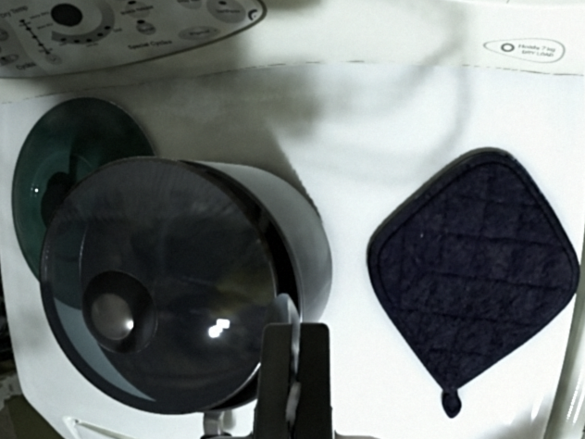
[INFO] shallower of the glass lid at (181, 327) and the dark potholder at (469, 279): the glass lid
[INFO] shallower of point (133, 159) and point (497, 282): point (133, 159)
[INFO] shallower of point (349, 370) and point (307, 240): point (307, 240)
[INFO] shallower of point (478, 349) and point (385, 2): point (385, 2)
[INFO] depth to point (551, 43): 11.0 inches
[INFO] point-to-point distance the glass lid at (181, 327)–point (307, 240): 4.1 inches
